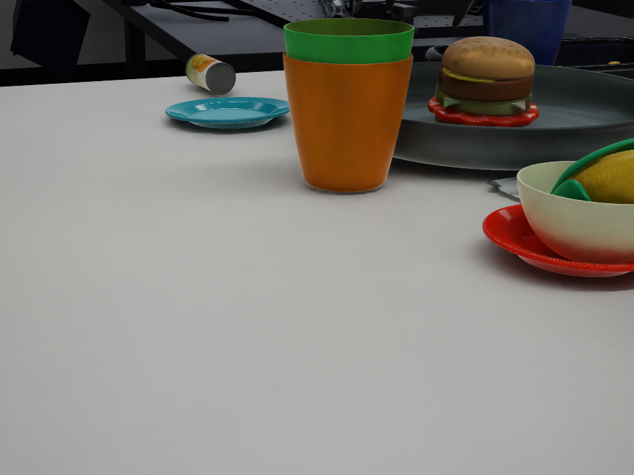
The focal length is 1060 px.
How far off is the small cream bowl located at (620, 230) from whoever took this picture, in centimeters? Around 48.8cm.
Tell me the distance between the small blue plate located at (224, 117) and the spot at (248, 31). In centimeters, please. Somewhere around 41.0cm.
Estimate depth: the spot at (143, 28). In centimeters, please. About 131.9cm from the camera.
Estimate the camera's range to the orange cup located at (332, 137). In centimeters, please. The orange cup located at (332, 137) sits about 62.1cm away.
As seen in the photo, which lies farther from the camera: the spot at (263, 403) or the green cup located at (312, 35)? Looks like the green cup located at (312, 35).
